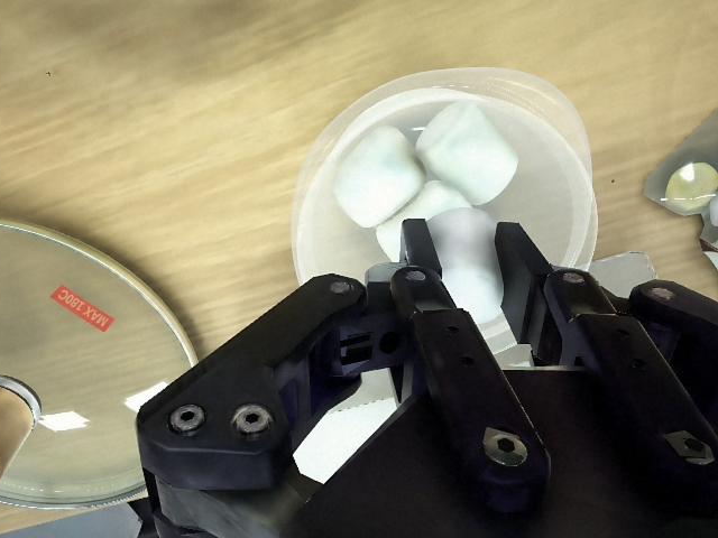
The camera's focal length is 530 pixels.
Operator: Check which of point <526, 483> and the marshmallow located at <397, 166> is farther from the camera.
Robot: The marshmallow located at <397, 166>.
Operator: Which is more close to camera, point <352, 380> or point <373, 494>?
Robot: Point <373, 494>.
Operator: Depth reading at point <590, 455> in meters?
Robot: 0.078 m.
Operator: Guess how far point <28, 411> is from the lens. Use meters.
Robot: 0.229 m.
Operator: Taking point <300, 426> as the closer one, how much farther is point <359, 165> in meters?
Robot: 0.075 m.
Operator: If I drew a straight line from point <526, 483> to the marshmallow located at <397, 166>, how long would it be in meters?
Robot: 0.133 m.
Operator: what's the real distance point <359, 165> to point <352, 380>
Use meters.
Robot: 0.086 m.
